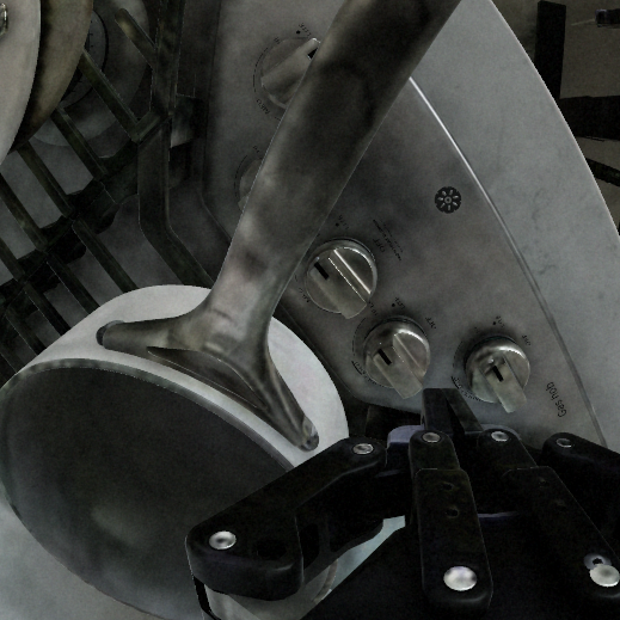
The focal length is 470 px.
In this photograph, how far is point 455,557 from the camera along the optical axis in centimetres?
6.9

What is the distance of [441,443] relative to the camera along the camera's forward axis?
116mm

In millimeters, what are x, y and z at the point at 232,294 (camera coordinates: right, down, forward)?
(-26, -5, 154)

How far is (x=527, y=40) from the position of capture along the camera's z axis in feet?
3.171

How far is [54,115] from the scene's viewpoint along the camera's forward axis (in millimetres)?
241

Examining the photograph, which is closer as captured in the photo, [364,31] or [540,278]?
[364,31]

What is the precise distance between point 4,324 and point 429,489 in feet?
1.174

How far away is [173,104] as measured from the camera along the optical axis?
0.238m

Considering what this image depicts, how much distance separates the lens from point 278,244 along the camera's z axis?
0.464ft

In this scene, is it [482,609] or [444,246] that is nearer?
[482,609]

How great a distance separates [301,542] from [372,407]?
0.812 ft

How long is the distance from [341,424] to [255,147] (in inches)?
6.60

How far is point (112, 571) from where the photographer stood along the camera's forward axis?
0.861 ft

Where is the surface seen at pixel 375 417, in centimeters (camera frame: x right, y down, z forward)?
(4.8, 7.9, 33.6)

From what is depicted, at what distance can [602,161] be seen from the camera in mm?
1047

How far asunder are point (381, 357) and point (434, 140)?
132 mm

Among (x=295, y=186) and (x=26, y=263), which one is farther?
(x=26, y=263)
